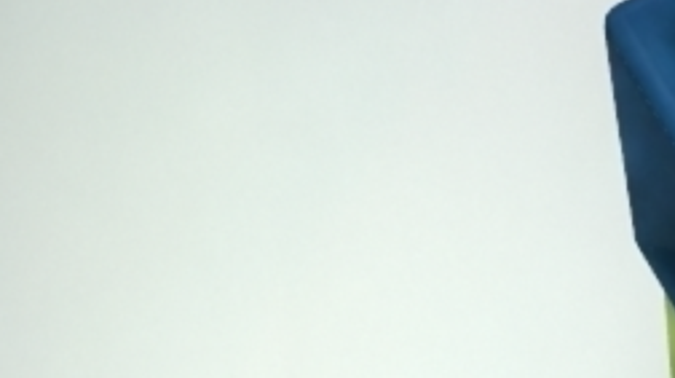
The surface at (258,135) — depth? Give it in millimetres.
The camera is 506 millimeters from the surface at (258,135).
Given the surface at (622,113) and the surface at (164,175), return the one farther from the camera.
It would be the surface at (164,175).
Can you estimate how far the surface at (483,68) is from the surface at (400,175)? Give it in millimetres.
I get 20 millimeters.
how far apart the surface at (512,127) and the surface at (258,135)
Give it in millimetres.
It's about 36 millimeters.
